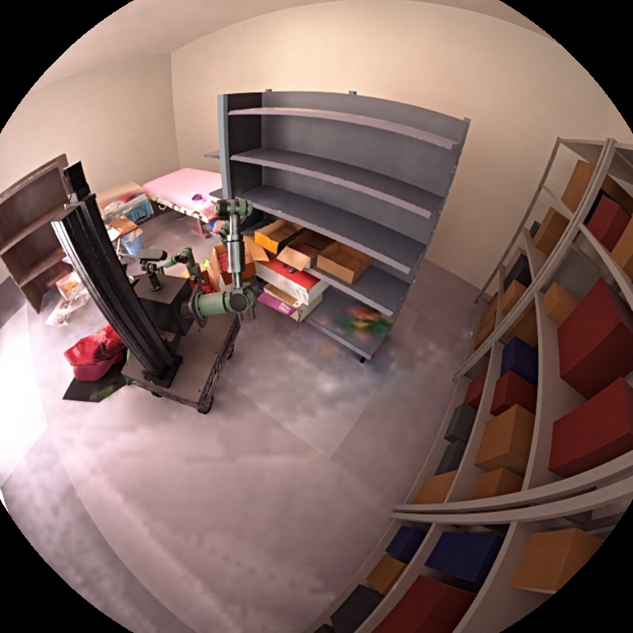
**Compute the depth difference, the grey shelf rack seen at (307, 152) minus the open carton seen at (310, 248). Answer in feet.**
-1

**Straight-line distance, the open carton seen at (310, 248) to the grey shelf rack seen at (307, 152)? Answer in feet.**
2

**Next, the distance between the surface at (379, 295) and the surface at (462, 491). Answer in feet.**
3

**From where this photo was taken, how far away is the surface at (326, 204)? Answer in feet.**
5

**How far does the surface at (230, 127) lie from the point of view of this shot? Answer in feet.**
4

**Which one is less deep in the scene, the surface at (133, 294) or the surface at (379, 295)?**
surface at (133, 294)

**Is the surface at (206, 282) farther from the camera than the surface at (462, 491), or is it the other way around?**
surface at (206, 282)

